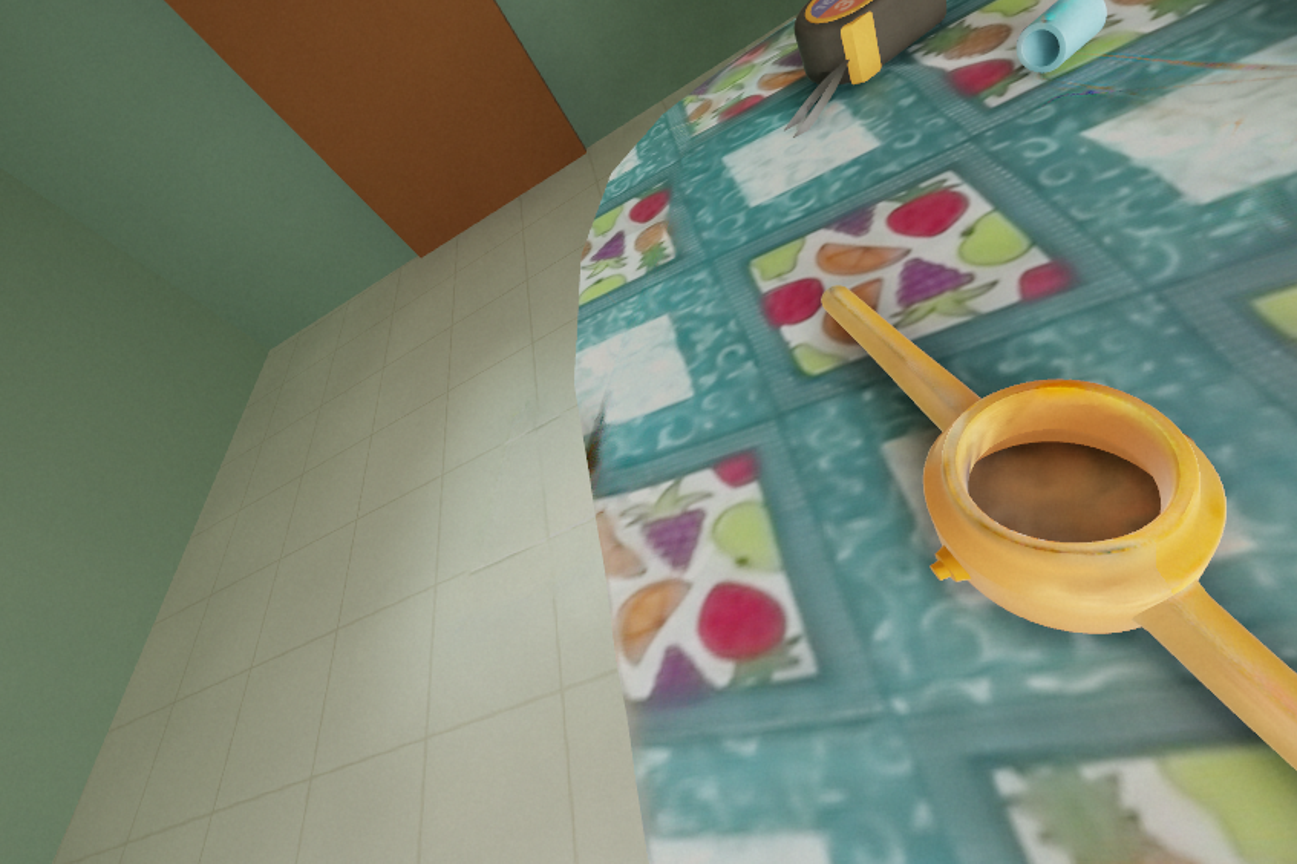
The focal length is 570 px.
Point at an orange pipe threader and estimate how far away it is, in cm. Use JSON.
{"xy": [1253, 687], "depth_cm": 10.9}
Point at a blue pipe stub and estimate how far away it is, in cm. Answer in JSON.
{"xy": [1051, 46], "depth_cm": 24.4}
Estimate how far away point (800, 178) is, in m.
0.288
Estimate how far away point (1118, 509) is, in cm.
15.0
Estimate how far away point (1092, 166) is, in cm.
20.9
